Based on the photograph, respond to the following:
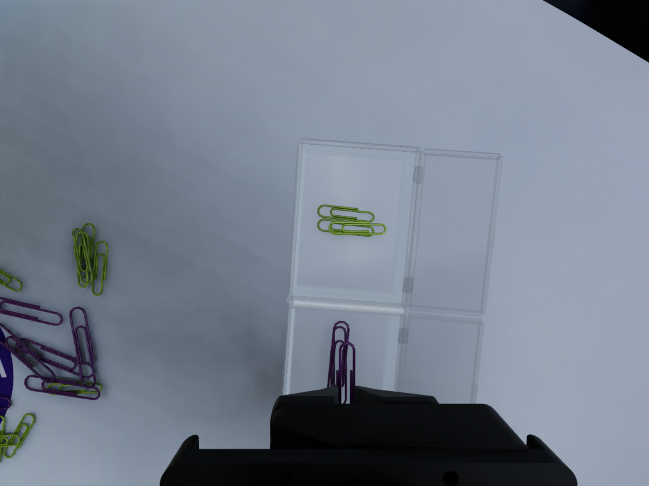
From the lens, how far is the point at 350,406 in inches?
4.72

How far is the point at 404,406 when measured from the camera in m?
0.120

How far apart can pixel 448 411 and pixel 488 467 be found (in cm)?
2.4

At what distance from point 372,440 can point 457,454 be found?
0.023 metres

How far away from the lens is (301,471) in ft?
0.309

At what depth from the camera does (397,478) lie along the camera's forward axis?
0.094 meters

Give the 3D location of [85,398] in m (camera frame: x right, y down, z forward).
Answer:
(-0.140, 0.091, 0.225)

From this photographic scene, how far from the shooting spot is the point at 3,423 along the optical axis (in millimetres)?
232

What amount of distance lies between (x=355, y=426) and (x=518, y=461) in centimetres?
4.3

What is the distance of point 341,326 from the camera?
22.5 centimetres

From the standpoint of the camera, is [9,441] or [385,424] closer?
[385,424]

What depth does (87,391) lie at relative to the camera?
0.757 feet

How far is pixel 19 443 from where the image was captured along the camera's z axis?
0.766 feet

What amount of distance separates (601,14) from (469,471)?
1223 mm

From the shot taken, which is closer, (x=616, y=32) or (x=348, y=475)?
(x=348, y=475)

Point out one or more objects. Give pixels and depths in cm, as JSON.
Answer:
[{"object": "purple clip", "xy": [338, 380], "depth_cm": 19.5}, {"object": "green clip", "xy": [345, 217], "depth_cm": 21.9}]

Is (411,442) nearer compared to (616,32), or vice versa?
(411,442)

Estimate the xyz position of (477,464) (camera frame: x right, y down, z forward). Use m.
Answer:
(0.037, 0.054, 0.094)
